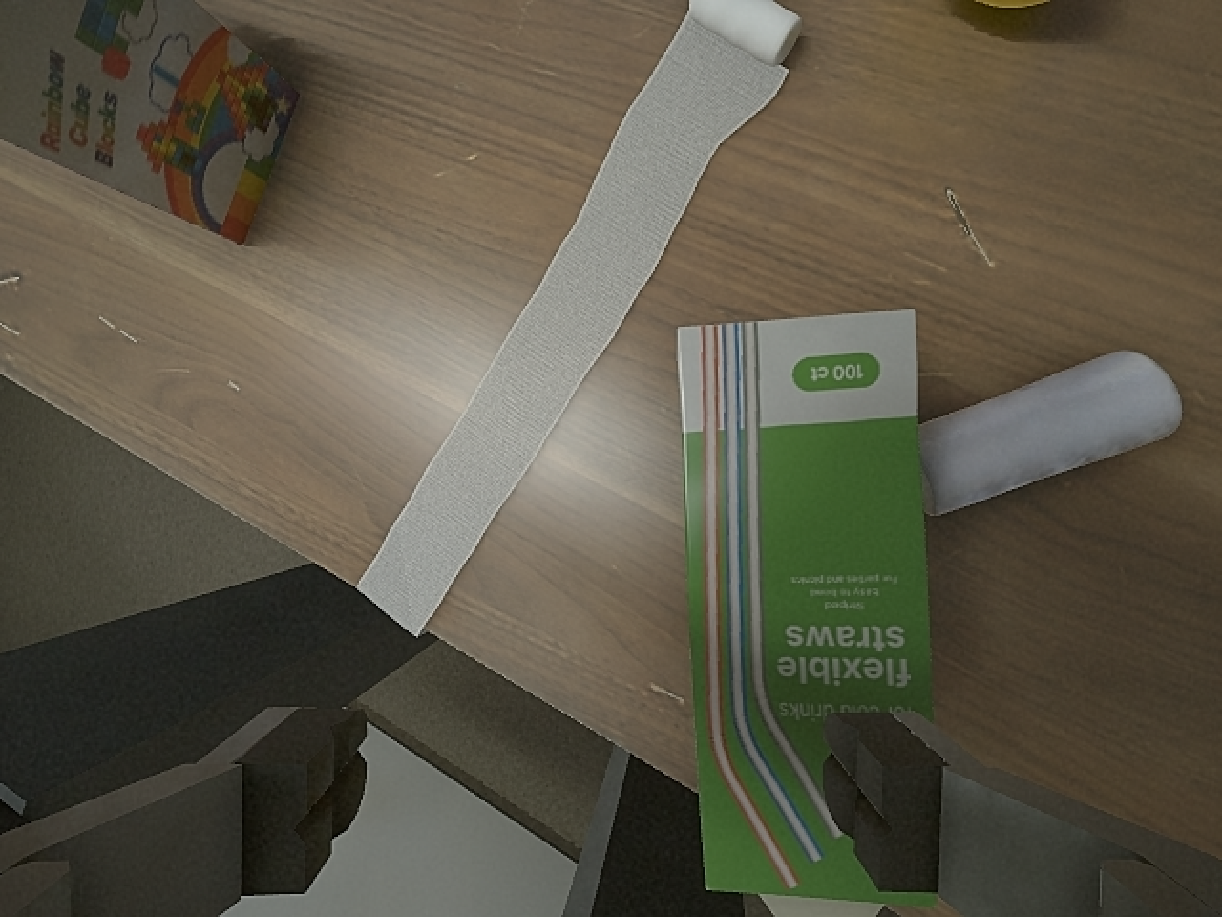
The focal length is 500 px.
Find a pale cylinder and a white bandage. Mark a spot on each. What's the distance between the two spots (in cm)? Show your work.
Pale cylinder: pixel (1112, 413), depth ≈ 17.2 cm
White bandage: pixel (716, 98), depth ≈ 22.1 cm
Offset in the image plane ≈ 19.2 cm
Depth offset = 22.1 − 17.2 = 4.9 cm
Total distance = √(offset in the image plane² + depth offset²) = √(19.2² + 4.9²) = 19.8 cm
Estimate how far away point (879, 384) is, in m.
0.160
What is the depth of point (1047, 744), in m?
0.203
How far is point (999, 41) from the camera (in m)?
0.202
